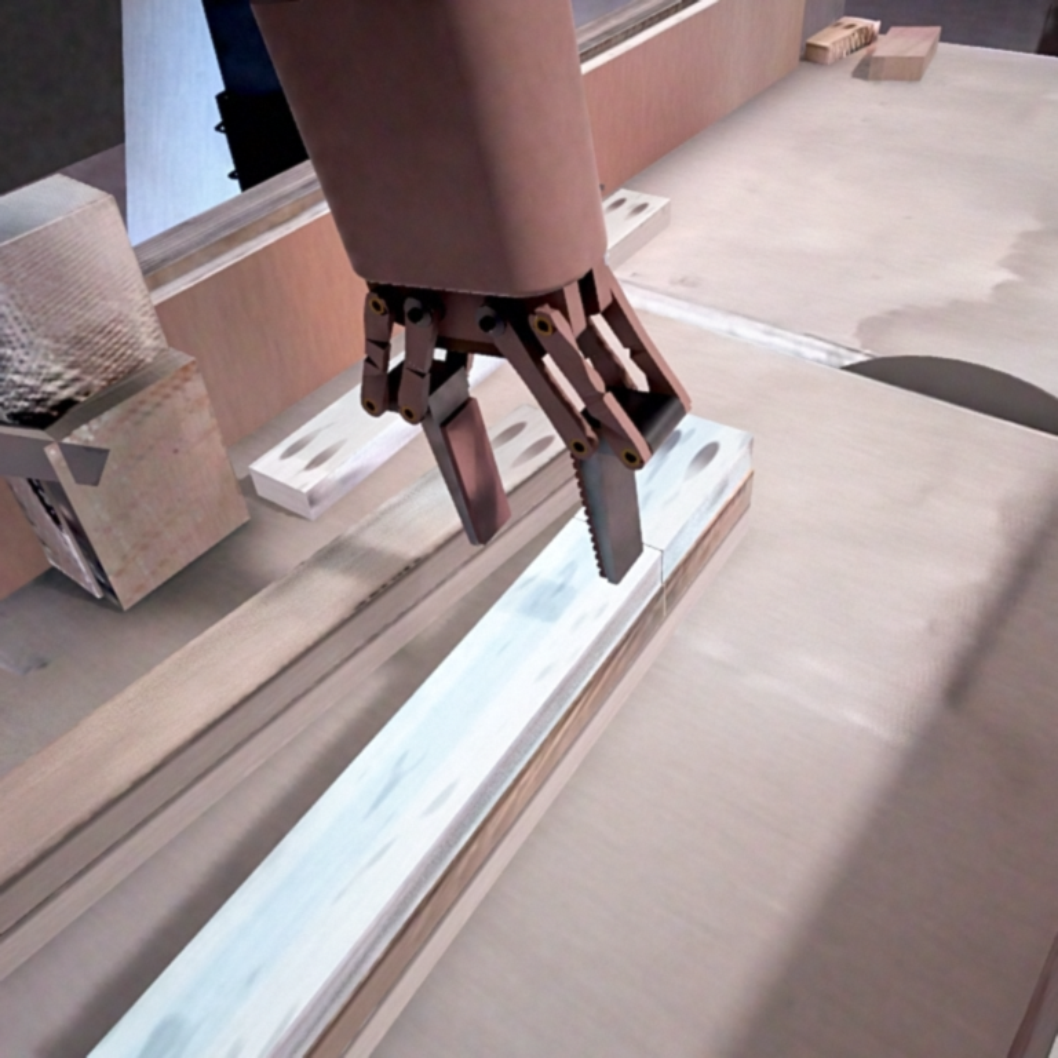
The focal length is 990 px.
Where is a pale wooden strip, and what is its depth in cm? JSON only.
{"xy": [305, 463], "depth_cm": 53.4}
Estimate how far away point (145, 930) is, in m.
0.37
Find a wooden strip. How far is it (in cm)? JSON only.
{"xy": [365, 657], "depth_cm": 44.0}
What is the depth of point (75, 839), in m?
0.35
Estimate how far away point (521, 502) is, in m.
0.48
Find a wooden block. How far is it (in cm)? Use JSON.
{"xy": [159, 504], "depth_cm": 48.0}
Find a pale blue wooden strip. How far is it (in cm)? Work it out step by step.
Pixel: (448, 747)
Edges: (341, 775), (444, 868)
Apparent size = sqrt((444 - 341)**2 + (868 - 775)**2) = 139 px
True size ~ 4.6 cm
Distance = focal length * true size / apparent size = 990 * 4.6 / 139 = 32.8 cm
